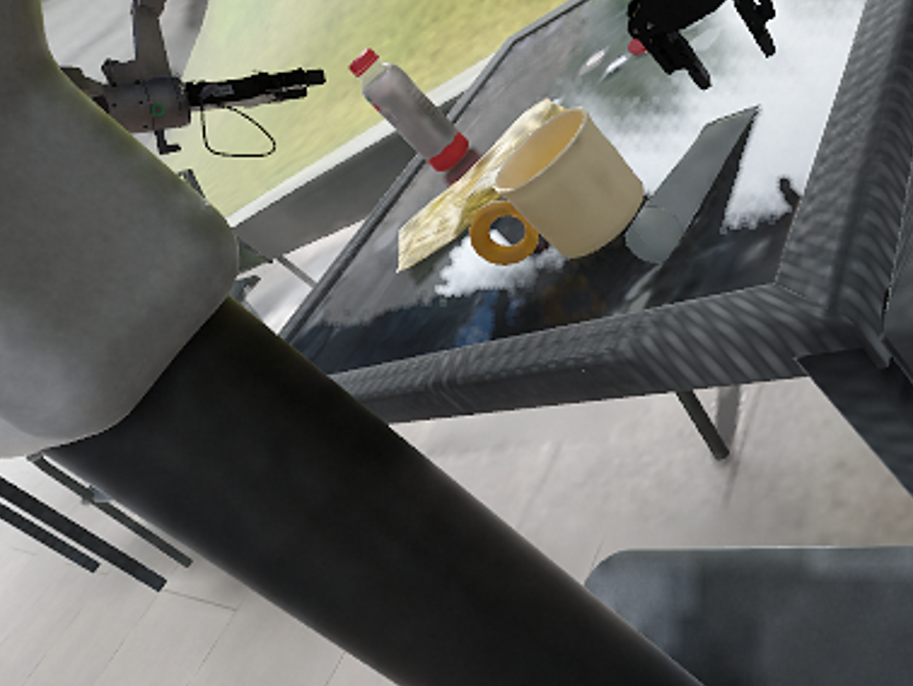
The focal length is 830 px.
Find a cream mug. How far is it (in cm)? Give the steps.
Location: (588, 208)
Endpoints: (480, 256), (617, 150)
Size in pixels = √((617 − 480)² + (256 − 150)²) = 173 px
Physical size ≈ 13.9 cm
Depth = focal length × physical size ÷ size in pixels = 830 × 13.9 ÷ 173 = 66.7 cm
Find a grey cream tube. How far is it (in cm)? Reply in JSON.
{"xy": [687, 199], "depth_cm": 56.4}
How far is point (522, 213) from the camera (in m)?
0.636
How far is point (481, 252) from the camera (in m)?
0.661
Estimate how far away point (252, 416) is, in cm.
47.3
